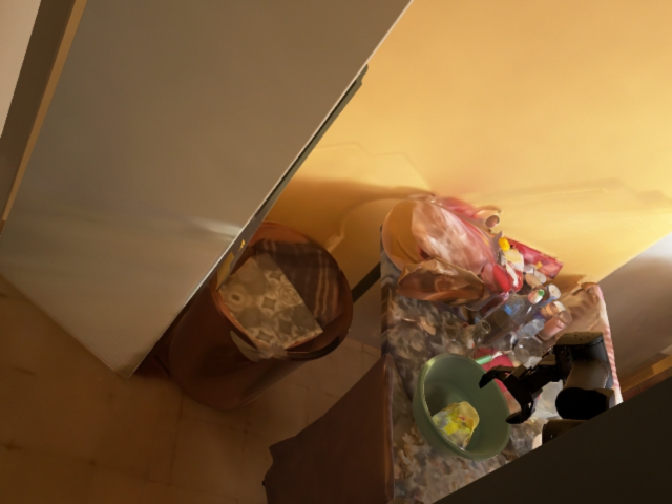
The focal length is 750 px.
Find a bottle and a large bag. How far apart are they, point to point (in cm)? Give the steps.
Bottle: at (507, 312), depth ≈ 211.0 cm
Large bag: at (402, 226), depth ≈ 215.6 cm
Offset across the image ≈ 38.2 cm
Depth offset = 215.6 − 211.0 = 4.6 cm
Distance = √(offset across the image² + depth offset²) = √(38.2² + 4.6²) = 38.5 cm
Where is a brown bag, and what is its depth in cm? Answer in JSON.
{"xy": [418, 277], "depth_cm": 216.7}
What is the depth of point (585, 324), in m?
2.451
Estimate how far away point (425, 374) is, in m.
1.920
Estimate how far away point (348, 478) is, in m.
1.805
